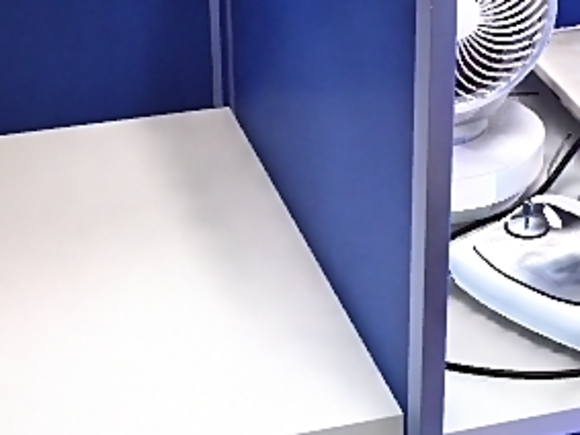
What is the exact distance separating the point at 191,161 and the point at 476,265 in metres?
0.379

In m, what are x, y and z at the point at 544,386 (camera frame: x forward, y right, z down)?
(1.430, 0.204, 0.136)

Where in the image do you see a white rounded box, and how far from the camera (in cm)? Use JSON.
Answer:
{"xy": [560, 290], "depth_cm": 146.1}

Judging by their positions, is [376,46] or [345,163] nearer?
[376,46]

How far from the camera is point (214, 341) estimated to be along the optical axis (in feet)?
4.909

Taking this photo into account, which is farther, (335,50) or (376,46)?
(335,50)

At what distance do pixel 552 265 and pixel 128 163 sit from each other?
481 millimetres

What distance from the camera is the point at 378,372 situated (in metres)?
1.452

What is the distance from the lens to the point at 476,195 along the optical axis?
64.06 inches

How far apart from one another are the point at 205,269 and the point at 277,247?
0.073 m

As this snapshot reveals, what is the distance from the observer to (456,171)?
162.4cm

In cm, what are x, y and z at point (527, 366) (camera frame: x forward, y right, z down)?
(145.6, 19.4, 12.1)

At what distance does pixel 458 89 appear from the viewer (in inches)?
65.25

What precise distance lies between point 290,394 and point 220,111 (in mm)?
513

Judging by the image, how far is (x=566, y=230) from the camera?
1525 millimetres

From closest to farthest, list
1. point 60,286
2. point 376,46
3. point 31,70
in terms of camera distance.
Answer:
point 376,46, point 60,286, point 31,70

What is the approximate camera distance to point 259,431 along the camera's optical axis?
1.386m

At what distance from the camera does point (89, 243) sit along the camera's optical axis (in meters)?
1.640
